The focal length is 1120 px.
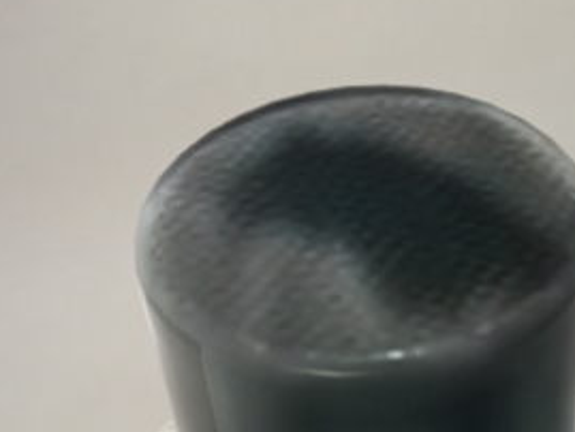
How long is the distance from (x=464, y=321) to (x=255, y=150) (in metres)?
0.020

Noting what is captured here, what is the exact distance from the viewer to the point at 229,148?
71mm

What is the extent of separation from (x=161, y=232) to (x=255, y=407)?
0.012 metres

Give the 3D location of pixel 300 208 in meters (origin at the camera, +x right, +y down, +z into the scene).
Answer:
(0.001, 0.000, 0.065)

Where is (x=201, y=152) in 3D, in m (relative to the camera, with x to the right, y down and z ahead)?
(-0.005, -0.004, 0.070)

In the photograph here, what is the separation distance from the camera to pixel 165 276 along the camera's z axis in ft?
0.203

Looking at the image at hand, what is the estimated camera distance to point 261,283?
61 mm

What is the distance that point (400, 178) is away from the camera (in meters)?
0.067

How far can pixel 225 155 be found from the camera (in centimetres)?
7.0

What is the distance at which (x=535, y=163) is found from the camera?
0.066 m

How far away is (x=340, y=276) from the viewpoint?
0.198ft

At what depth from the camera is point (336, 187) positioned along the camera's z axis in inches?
2.62

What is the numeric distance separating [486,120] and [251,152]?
15mm

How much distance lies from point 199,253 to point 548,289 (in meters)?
0.019

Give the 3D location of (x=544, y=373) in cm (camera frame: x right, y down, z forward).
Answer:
(1.4, 0.9, 6.0)

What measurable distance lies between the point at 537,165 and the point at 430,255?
0.010 metres

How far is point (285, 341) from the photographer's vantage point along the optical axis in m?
0.057
